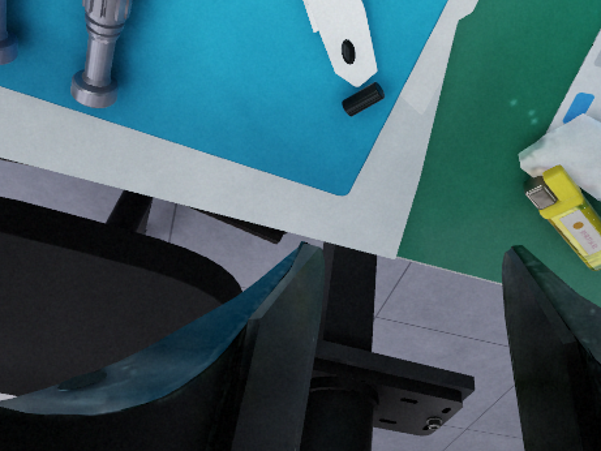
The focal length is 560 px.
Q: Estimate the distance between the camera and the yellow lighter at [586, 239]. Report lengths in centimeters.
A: around 28.3 centimetres
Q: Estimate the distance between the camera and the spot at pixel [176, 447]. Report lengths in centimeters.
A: around 7.5 centimetres
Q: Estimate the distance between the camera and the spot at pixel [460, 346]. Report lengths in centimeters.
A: around 174.6 centimetres
